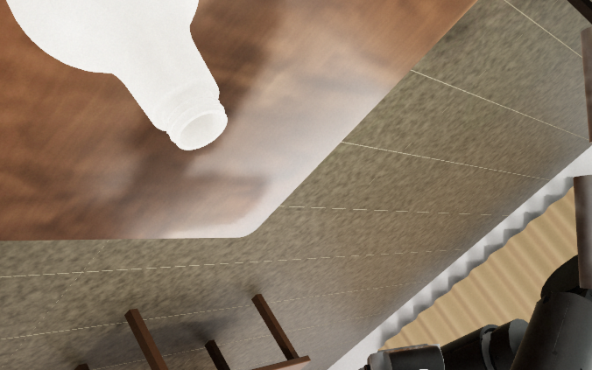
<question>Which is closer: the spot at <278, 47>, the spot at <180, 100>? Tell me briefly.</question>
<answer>The spot at <180, 100> is closest.</answer>
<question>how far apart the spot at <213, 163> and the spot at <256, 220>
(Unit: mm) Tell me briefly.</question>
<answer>They're about 164mm apart.</answer>
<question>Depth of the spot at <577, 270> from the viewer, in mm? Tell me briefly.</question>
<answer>Roughly 549mm.</answer>
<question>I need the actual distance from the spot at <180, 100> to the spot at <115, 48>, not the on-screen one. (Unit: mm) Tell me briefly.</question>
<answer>About 40mm.</answer>
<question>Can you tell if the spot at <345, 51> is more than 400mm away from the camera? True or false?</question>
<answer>true</answer>
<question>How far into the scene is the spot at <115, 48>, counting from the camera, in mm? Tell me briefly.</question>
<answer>Estimated at 305mm.</answer>
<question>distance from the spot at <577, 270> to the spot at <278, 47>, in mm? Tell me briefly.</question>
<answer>Straight line: 291mm.</answer>
